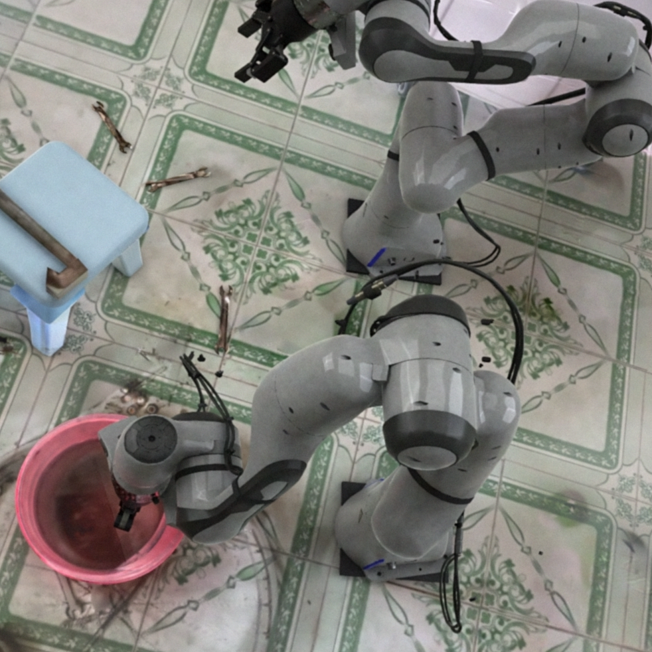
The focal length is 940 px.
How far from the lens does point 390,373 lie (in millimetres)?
1100

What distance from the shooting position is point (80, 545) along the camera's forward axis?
153.8 cm

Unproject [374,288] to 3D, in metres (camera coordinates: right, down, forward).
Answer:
(0.060, -0.046, 1.155)

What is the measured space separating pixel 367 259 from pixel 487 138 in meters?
0.408

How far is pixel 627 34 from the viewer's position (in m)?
1.407

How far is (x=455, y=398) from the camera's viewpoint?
1067 mm

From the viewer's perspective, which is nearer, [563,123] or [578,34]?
[578,34]

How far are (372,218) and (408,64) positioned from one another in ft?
1.616

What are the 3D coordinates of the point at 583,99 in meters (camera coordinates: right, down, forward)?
(0.424, -0.372, 1.556)

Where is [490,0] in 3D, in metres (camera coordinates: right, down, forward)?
(0.315, -0.622, 1.817)

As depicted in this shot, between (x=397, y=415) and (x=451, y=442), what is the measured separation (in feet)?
0.222

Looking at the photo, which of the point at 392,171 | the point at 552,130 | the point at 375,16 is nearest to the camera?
the point at 375,16

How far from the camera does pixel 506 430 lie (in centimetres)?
114.9

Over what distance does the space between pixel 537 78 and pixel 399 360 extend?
1079mm

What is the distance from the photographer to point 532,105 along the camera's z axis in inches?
63.42

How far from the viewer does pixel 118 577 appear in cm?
147.4

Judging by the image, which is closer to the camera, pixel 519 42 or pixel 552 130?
pixel 519 42

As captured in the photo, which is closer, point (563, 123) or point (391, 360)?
point (391, 360)

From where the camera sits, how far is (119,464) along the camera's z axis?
1.300m

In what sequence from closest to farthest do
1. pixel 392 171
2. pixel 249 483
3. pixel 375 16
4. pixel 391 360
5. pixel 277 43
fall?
1. pixel 391 360
2. pixel 249 483
3. pixel 375 16
4. pixel 277 43
5. pixel 392 171

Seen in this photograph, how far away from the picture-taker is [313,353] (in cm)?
111.1

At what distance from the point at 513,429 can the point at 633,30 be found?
0.662 metres

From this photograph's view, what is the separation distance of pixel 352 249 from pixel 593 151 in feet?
1.820
